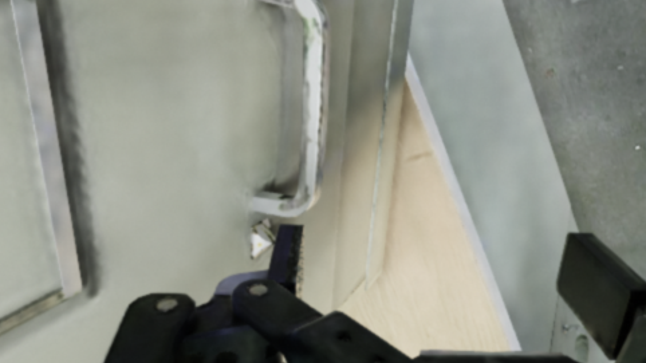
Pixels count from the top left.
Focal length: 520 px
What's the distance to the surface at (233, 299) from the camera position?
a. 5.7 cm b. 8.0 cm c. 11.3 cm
c. 11.3 cm
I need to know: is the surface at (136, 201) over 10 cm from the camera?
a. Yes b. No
a. Yes
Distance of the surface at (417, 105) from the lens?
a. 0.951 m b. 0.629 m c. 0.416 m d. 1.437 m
c. 0.416 m
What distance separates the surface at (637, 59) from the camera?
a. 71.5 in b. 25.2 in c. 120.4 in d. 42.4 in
d. 42.4 in
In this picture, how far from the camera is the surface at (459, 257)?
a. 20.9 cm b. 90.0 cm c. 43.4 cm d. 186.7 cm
c. 43.4 cm
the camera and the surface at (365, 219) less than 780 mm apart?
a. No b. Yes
b. Yes
